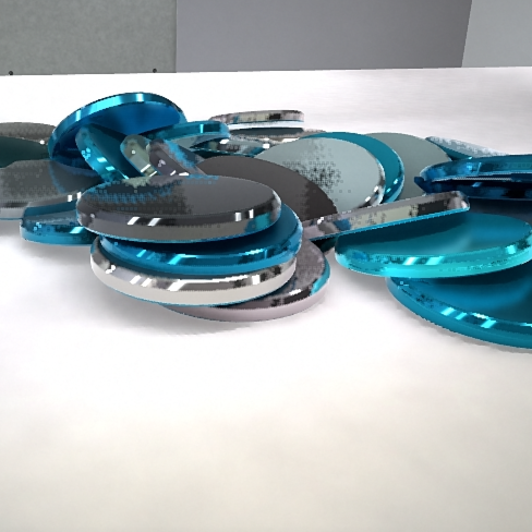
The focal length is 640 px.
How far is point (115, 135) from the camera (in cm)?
12.2
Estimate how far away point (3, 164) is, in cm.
12.2
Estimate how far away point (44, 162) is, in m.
0.124
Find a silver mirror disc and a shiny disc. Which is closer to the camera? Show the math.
Silver mirror disc: at (154, 289), depth ≈ 7.4 cm
Shiny disc: at (36, 196), depth ≈ 10.4 cm
Depths: 7.4 < 10.4
Closer: silver mirror disc
